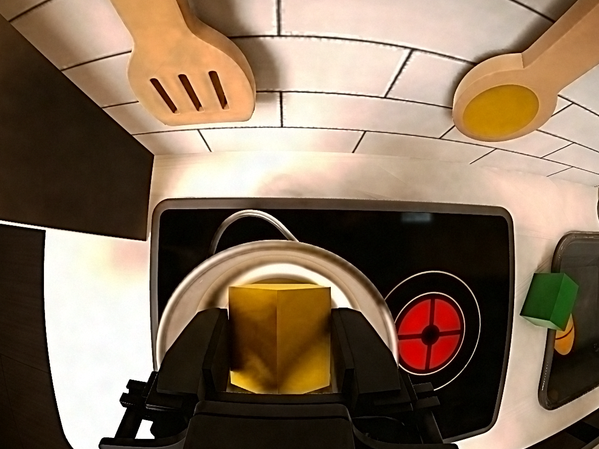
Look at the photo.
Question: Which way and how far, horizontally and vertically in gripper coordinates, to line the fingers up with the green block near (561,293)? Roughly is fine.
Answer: Move the gripper 21 cm to the right and 2 cm down.

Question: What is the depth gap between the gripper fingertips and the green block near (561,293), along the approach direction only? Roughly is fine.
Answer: Approx. 3 cm.

